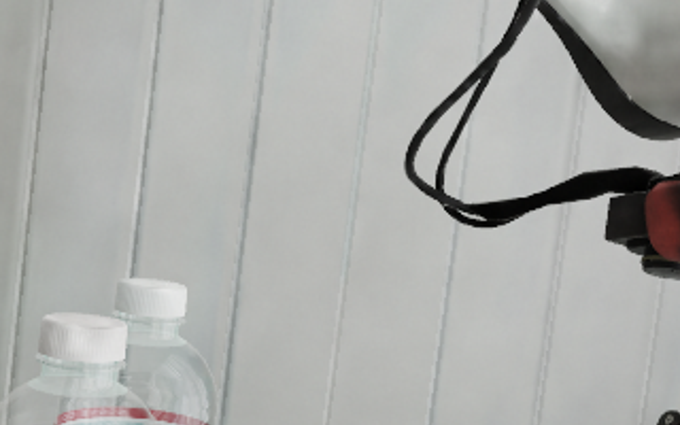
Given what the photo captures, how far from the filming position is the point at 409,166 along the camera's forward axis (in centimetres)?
67.1

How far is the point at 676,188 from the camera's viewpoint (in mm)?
586

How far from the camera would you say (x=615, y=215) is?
62.9 centimetres

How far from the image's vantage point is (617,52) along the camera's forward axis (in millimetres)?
658

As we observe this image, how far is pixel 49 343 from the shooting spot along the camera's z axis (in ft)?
1.52

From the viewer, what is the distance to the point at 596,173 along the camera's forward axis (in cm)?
64.5

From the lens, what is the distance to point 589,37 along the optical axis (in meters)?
0.66

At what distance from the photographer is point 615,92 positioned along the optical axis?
26.51 inches
